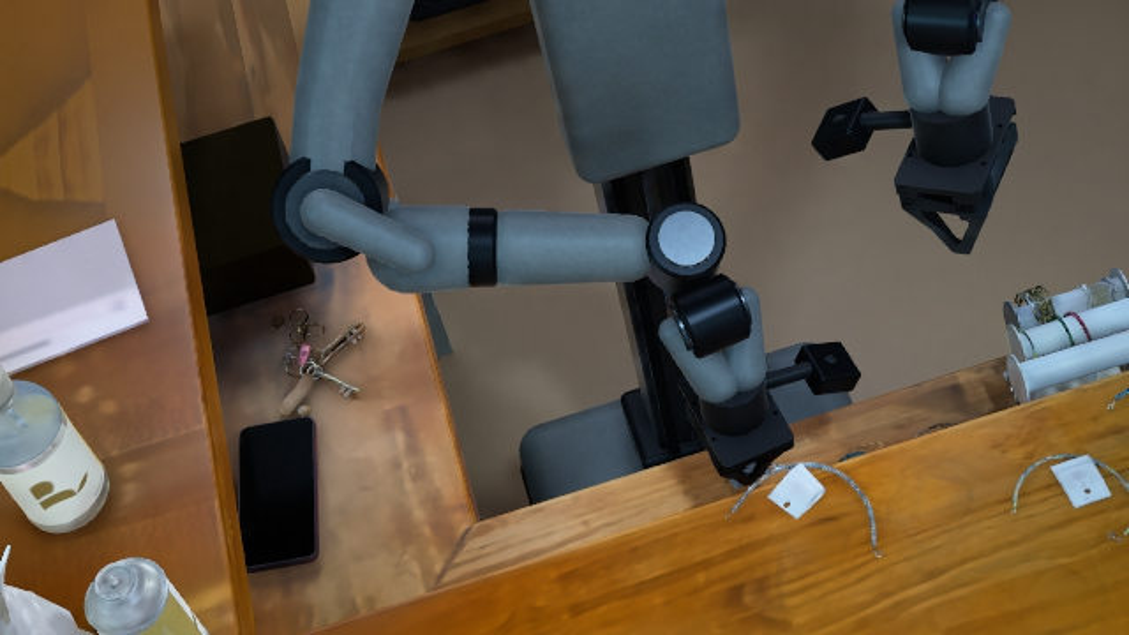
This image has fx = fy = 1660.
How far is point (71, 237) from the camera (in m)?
1.572
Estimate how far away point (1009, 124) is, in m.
1.270
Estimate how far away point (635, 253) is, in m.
1.309
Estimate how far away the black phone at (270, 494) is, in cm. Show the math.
Actual size: about 8.0 cm
Edges: (238, 494), (319, 494)
Size in pixels = 319 - 238 = 81 px
Distance from the camera = focal length * actual size / size in pixels = 1660 * 8.0 / 81 = 164.0 cm
